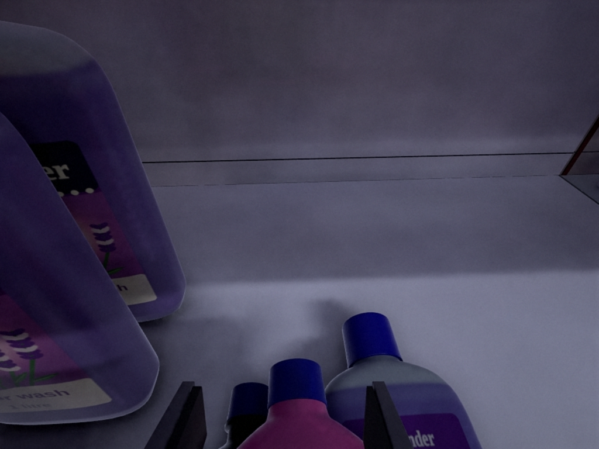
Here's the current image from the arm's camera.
**Question:** Could you tell me how far to the left or right the point at (528,31) is from the fingers? Answer in cm. Answer in a sentence.
**Answer:** The TCP must translate sideways to align with the point at (528,31), by 26.3 cm to the right.

**Question:** How much higher or lower than the tool line is the point at (446,107), as seen by the wrist camera? Answer in cm. Answer in a sentence.
**Answer:** Aligning the fingers with the point at (446,107), as seen in the wrist camera, takes a vertical move of 13.8 cm up.

**Question:** Sighting down the gripper, is the point at (334,273) within 4 cm of that line?
**Answer:** Nope.

